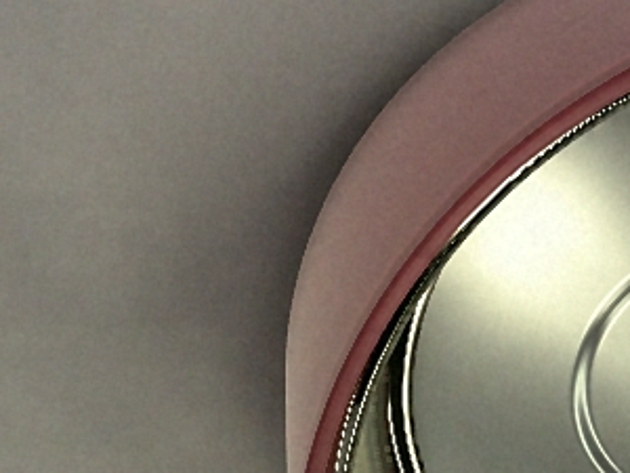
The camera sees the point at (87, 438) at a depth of 0.22 meters.
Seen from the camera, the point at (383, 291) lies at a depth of 0.14 meters.
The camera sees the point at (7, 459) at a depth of 0.22 meters.
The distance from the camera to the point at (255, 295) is 0.21 meters.
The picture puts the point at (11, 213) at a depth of 0.21 meters.
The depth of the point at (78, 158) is 0.21 meters.
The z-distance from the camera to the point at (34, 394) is 0.22 meters.
